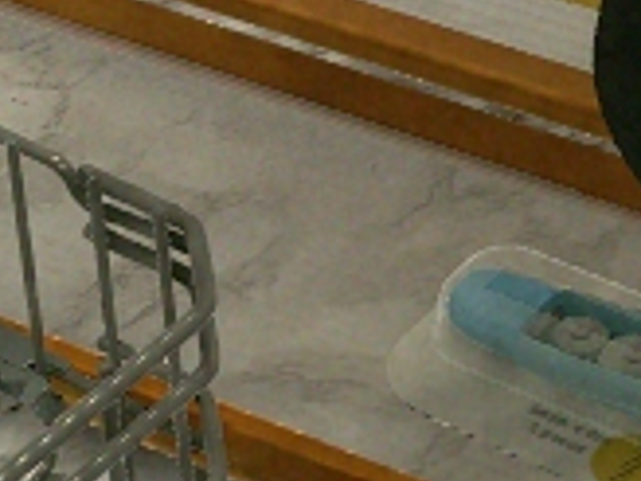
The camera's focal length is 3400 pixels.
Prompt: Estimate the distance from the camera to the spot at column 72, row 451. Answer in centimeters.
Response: about 106.9 cm

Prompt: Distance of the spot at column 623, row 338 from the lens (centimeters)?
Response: about 104.1 cm

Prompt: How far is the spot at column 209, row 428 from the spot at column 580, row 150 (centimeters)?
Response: about 25.0 cm

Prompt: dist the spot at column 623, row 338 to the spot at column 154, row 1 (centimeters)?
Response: about 29.6 cm

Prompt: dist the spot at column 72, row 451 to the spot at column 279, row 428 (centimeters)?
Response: about 7.8 cm

